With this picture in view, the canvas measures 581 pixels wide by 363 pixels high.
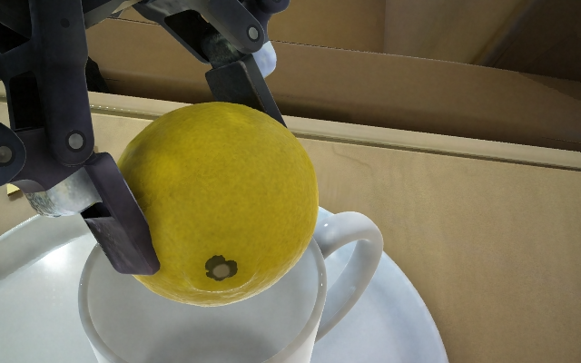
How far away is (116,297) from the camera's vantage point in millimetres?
272

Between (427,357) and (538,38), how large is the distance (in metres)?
0.402

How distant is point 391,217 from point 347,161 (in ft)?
0.192

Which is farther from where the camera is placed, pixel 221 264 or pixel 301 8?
pixel 301 8

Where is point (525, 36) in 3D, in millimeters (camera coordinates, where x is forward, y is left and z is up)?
(619, -223, 137)

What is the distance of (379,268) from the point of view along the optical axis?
0.368 meters

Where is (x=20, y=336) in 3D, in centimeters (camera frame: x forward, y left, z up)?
(33.5, 13.9, -8.0)

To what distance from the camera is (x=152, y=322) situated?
12.03 inches

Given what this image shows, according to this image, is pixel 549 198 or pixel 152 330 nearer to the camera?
pixel 152 330

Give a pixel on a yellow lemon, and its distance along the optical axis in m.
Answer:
(212, 188), 0.183 m

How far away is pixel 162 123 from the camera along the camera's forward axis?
200mm

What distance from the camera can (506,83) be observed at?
2.023ft

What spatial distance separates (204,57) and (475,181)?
0.901ft

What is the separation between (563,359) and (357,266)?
0.450ft

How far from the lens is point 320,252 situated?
0.836 feet

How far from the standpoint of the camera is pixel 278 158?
19.4cm

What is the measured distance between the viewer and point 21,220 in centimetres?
40.4
